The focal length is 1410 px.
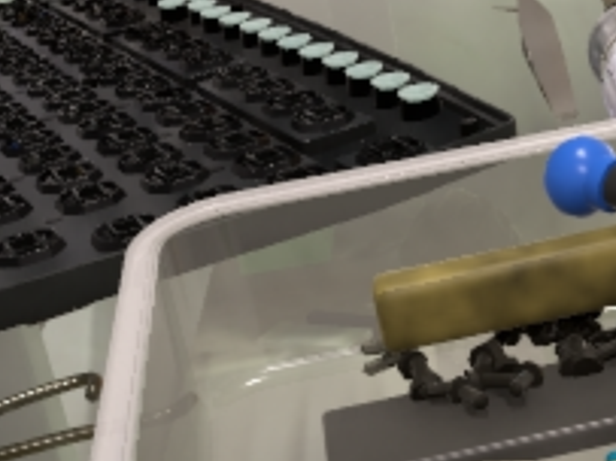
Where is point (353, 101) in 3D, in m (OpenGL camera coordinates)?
(0.012, 0.033, -0.367)

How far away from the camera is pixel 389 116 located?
0.350 metres

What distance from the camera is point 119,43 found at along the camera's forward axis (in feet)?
1.532

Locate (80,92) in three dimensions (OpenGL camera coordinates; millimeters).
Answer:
(-63, 39, -404)

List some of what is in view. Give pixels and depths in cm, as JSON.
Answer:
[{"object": "dark grey flat bar", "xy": [356, 447], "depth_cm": 20.4}, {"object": "olive brown rectangular bar", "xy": [553, 280], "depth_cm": 21.9}]

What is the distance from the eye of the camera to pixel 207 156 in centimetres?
33.8

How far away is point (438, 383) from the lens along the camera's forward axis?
0.210 meters

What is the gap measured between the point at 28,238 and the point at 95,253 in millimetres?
18

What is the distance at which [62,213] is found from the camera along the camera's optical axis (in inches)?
12.52

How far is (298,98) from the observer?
1.182ft

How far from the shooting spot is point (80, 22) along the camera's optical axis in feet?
1.672

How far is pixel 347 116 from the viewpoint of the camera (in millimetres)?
342
